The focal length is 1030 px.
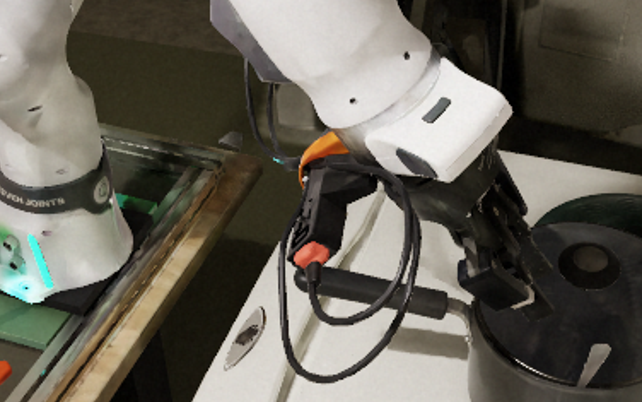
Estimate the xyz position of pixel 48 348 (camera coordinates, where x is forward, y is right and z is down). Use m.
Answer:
(1.174, -0.300, 0.162)

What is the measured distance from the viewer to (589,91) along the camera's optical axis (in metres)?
2.49

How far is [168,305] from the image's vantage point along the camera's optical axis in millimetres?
1284

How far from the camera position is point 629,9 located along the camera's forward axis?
2317 millimetres

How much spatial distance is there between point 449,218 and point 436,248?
441 mm

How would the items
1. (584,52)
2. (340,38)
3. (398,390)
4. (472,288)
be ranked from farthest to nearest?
1. (584,52)
2. (398,390)
3. (472,288)
4. (340,38)

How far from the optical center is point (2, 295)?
4.059 ft

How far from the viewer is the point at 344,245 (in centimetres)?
116.8

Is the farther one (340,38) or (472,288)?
(472,288)

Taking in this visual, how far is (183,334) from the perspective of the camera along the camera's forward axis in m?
2.27

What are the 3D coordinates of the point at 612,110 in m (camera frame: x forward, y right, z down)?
(2.493, 0.715, -0.223)

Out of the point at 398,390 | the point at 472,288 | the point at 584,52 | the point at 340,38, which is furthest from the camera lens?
the point at 584,52

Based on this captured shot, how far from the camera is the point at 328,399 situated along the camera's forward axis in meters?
0.98

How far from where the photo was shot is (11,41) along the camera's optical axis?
95.4cm

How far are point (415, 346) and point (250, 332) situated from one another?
7.59 inches

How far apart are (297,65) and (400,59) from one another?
0.06 metres

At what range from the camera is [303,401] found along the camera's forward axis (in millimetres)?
990

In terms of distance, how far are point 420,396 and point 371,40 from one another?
459 mm

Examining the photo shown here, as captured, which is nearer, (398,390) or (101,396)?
(398,390)

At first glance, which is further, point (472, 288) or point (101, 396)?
point (101, 396)

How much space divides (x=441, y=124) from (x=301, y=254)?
0.13m

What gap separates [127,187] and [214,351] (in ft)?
2.84

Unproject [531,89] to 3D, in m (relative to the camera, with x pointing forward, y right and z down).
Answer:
(2.563, 0.529, -0.279)
